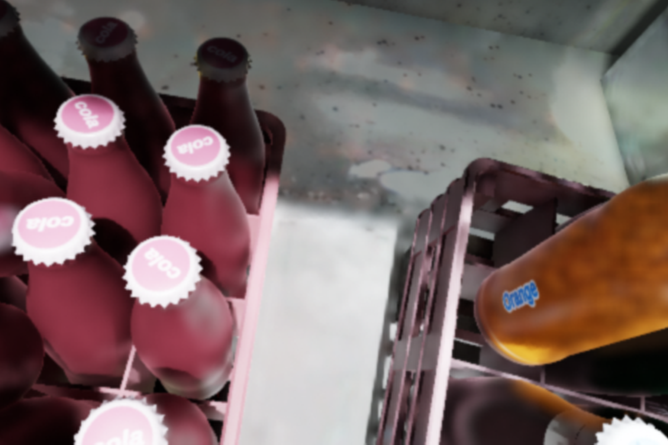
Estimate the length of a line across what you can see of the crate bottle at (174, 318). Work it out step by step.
Actual size: about 5.0 cm
Edges: (130, 324), (230, 311)
Size in pixels = sqrt((230 - 130)^2 + (324 - 311)^2) = 101 px
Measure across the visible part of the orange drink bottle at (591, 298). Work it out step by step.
Actual size: about 5.4 cm
Edges: (569, 224), (605, 344)
Size in pixels = sqrt((605 - 569)^2 + (344 - 224)^2) = 125 px
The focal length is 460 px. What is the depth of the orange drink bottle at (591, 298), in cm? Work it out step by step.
Distance from the camera = focal length * actual size / size in pixels = 460 * 5.4 / 125 = 19.9 cm
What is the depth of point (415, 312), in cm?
32.9
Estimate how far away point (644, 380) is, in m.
0.228
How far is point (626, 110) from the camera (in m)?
0.559
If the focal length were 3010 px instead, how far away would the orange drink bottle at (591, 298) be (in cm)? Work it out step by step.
Distance from the camera = focal length * actual size / size in pixels = 3010 * 5.4 / 125 = 130.0 cm
